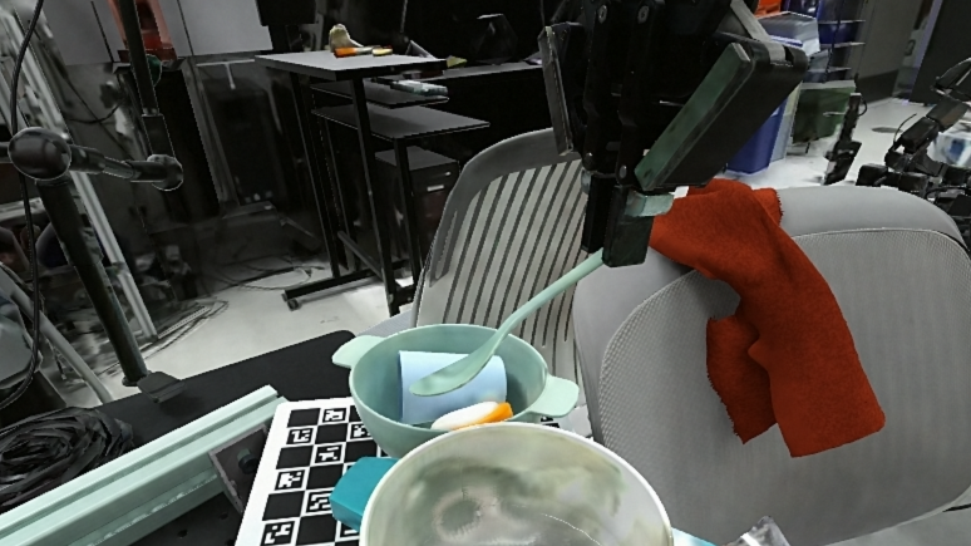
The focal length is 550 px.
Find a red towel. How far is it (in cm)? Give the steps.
Position in the image: (795, 343)
Edges: (706, 343), (830, 289)
Size in the image = sqrt((830 - 706)**2 + (343 - 289)**2) = 135 px
Physical size ~ 9.7 cm
Distance from the camera = focal length * physical size / size in the image = 550 * 9.7 / 135 = 39.5 cm
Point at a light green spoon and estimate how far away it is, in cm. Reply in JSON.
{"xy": [479, 358], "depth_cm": 26.6}
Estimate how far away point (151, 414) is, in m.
0.49
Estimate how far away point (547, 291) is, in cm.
26.3
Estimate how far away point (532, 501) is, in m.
0.30
